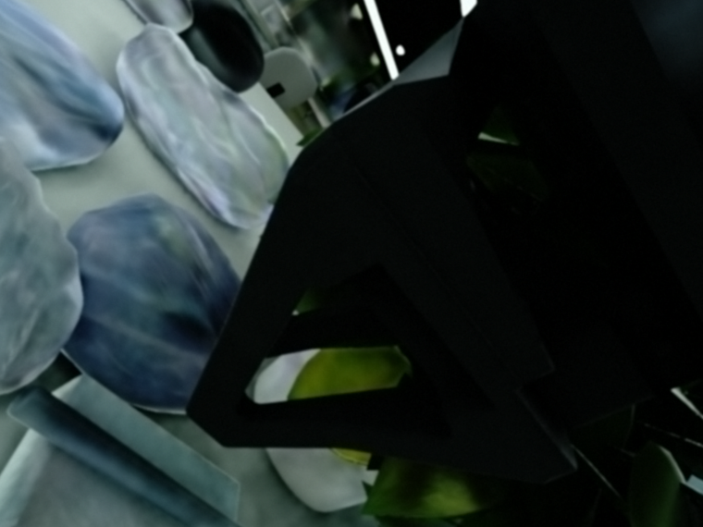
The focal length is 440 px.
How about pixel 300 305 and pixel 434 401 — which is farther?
pixel 300 305

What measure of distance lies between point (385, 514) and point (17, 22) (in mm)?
290

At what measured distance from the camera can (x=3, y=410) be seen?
0.480 feet

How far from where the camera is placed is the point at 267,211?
439 millimetres

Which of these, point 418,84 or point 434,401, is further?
point 434,401

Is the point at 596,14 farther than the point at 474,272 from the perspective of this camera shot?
No

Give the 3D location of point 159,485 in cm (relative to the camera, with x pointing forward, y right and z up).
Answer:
(14.4, -6.2, -7.3)

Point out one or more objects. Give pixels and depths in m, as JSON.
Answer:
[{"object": "thin dark bar", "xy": [64, 427], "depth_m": 0.128}]

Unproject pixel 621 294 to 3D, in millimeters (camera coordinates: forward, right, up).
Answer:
(64, 41, -5)

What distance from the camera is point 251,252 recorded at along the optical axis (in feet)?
1.412

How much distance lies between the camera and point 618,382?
6.5cm

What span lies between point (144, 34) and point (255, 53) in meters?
0.231

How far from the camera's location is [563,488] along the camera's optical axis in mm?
129

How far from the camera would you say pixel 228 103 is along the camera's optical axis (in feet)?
1.564

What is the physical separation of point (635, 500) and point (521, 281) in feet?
0.187

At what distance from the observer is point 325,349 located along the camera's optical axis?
0.189 m

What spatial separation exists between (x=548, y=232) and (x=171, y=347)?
0.539 feet

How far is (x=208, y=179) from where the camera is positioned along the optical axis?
375 millimetres
